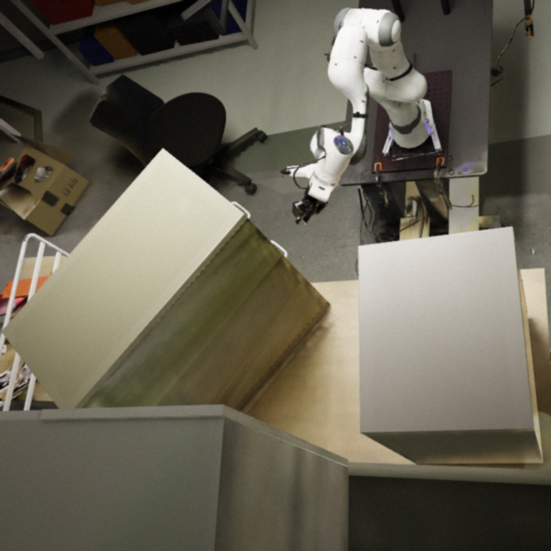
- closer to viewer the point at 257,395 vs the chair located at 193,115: the point at 257,395
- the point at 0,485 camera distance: 1.24 meters
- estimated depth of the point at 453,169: 2.63 meters
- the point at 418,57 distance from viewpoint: 2.90 meters
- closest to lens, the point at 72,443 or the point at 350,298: the point at 72,443
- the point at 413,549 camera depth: 2.89 meters
